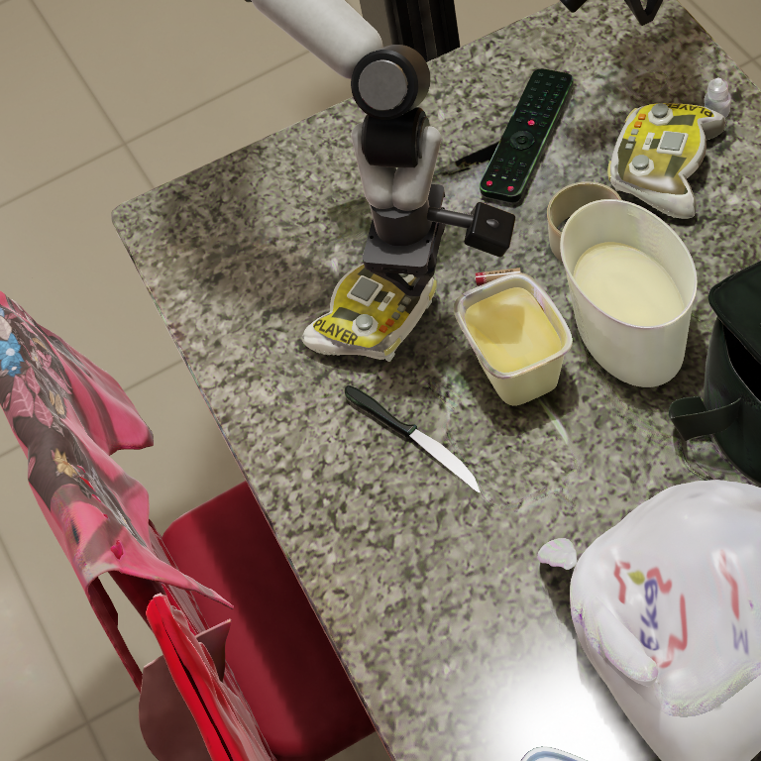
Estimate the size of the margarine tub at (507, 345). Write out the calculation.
True size: about 13.0 cm
Edge pixels: (489, 282), (549, 392)
Apparent size = sqrt((549 - 489)^2 + (392 - 282)^2) = 125 px
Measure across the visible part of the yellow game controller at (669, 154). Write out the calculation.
True size: about 9.8 cm
Edge pixels: (618, 137), (699, 165)
Apparent size = sqrt((699 - 618)^2 + (165 - 137)^2) = 86 px
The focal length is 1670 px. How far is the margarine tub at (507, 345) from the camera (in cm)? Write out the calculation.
Depth = focal length * true size / apparent size = 1670 * 13.0 / 125 = 173.7 cm
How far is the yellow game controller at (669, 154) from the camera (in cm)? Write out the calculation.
Depth = focal length * true size / apparent size = 1670 * 9.8 / 86 = 190.3 cm
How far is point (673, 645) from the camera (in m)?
1.462
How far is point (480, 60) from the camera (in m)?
2.025
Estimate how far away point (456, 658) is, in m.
1.591
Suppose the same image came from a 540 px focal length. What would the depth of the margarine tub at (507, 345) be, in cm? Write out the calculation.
Depth = focal length * true size / apparent size = 540 * 13.0 / 125 = 56.2 cm
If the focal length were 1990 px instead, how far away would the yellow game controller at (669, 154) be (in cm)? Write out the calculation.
Depth = focal length * true size / apparent size = 1990 * 9.8 / 86 = 226.8 cm
